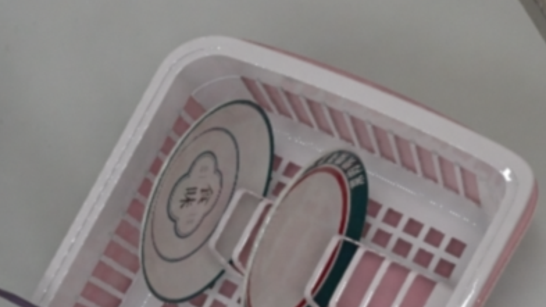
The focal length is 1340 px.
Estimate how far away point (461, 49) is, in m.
1.173
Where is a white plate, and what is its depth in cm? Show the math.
Position in the image: (175, 263)
Endpoints: (151, 294), (256, 104)
Span in pixels = √((256 - 151)² + (294 - 104)²) = 217 px
Actual span ≈ 17.8 cm
Distance = focal length × actual span / span in pixels = 1340 × 17.8 / 217 = 109.9 cm
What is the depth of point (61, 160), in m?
1.249
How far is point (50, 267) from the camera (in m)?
1.061
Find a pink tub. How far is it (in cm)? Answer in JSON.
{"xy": [527, 221], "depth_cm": 97.9}
